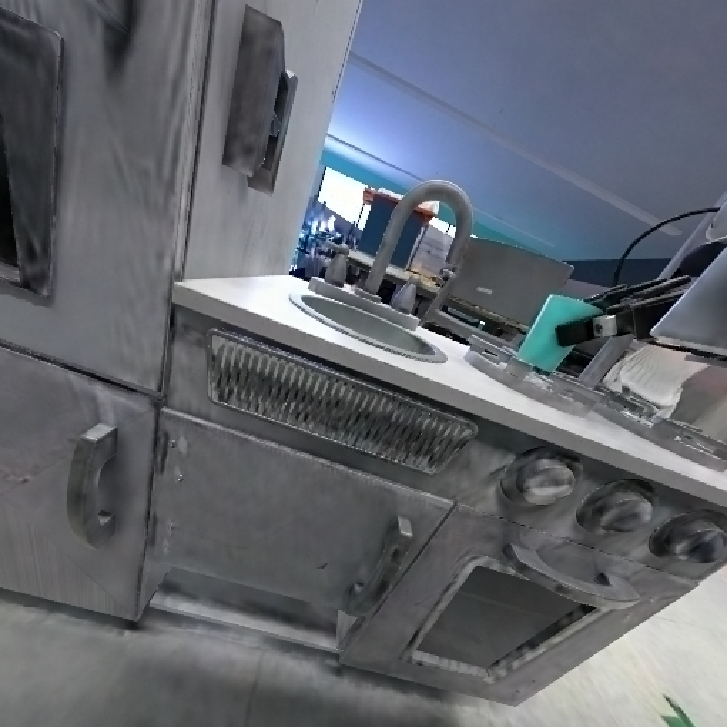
Prompt: What depth does the camera see the toy sink bowl near <379, 331> at?
Response: 35.2 centimetres

Prompt: closest to cam between the faucet spout near <465, 217> and the toy oven door near <511, 586>?
Response: the toy oven door

Prompt: Find out if the toy cabinet door near <30, 463> is farther than 40 centimetres from the camera
Response: no

Prompt: If you stretched a string from the toy sink bowl near <379, 331> straight to the toy oven door near <511, 586>, how long would it be?
Response: 30.9 centimetres

